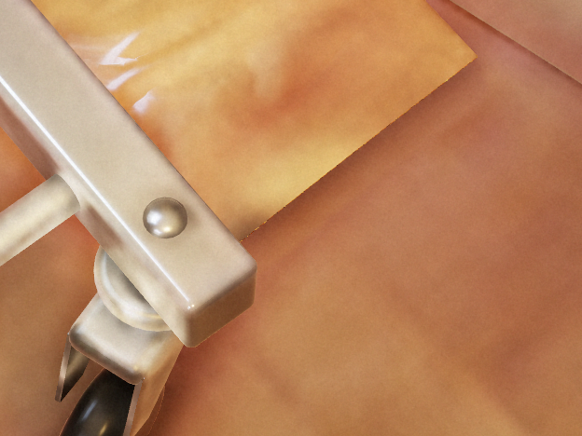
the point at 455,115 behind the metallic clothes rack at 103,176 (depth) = 15.8 cm
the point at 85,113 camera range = 74.6 cm
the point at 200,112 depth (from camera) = 85.3 cm
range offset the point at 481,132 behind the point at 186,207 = 15.9 cm
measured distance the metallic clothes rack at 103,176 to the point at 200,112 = 12.0 cm
